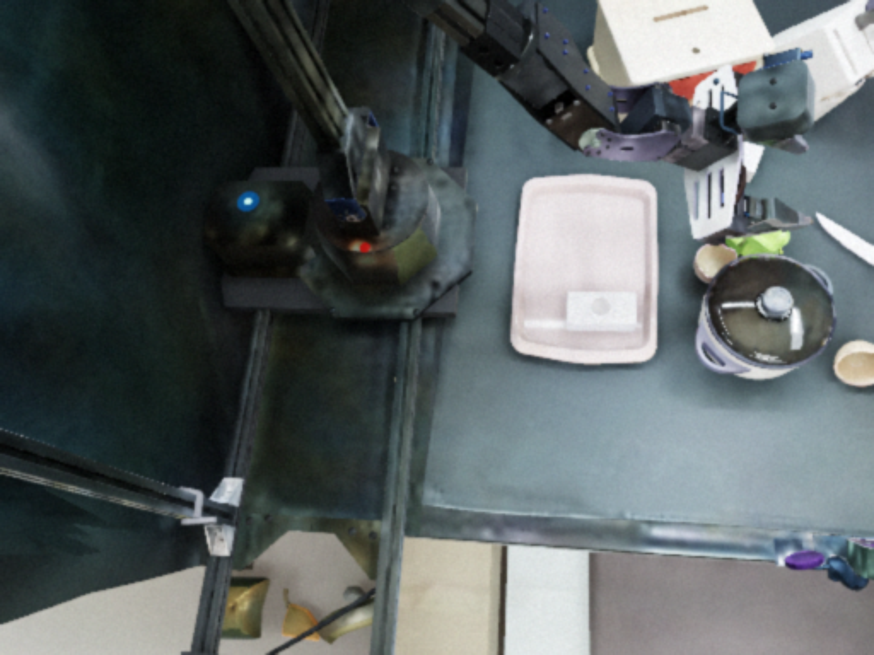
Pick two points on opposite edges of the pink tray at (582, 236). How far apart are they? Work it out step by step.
True span ≈ 15.0 cm
Edge pixels: (515, 268), (657, 268)
Span in pixels = 657 - 515 = 142 px
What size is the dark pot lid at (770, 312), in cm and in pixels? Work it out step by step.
True span ≈ 11.6 cm
Edge pixels: (770, 254), (770, 370)
Span in pixels = 370 - 254 = 116 px
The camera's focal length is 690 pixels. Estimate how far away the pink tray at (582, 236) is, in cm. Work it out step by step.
Distance = focal length * true span / span in pixels = 690 * 15.0 / 142 = 72.9 cm
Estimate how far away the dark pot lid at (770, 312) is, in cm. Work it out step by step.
Distance = focal length * true span / span in pixels = 690 * 11.6 / 116 = 69.0 cm
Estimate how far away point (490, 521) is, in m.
0.673
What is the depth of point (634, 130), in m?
0.561
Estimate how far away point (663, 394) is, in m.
0.697
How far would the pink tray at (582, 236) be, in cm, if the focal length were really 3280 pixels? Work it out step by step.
Distance = focal length * true span / span in pixels = 3280 * 15.0 / 142 = 346.5 cm
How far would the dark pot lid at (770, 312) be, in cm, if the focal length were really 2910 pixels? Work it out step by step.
Distance = focal length * true span / span in pixels = 2910 * 11.6 / 116 = 291.0 cm
